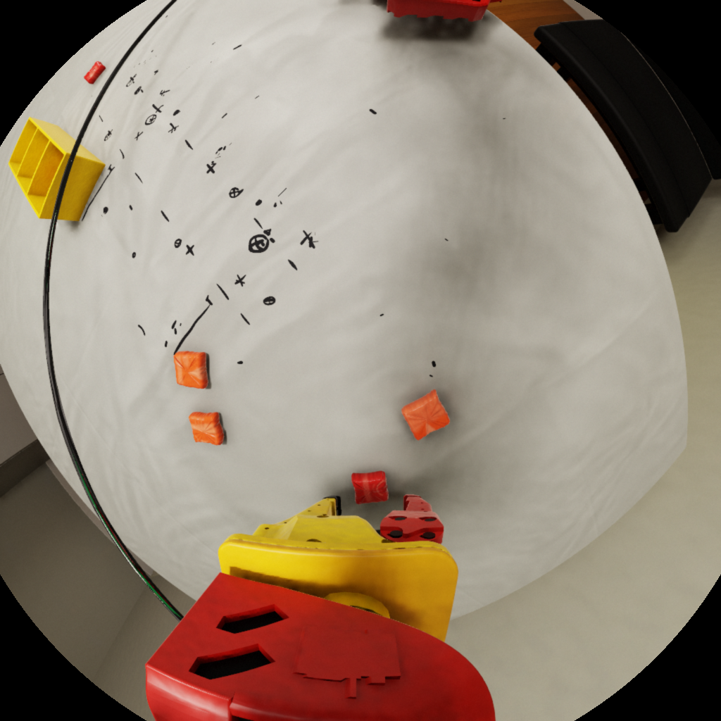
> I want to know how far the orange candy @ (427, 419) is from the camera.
14.8 centimeters.
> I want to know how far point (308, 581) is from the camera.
6.0 centimeters.
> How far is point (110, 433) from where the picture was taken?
17.4 centimeters.
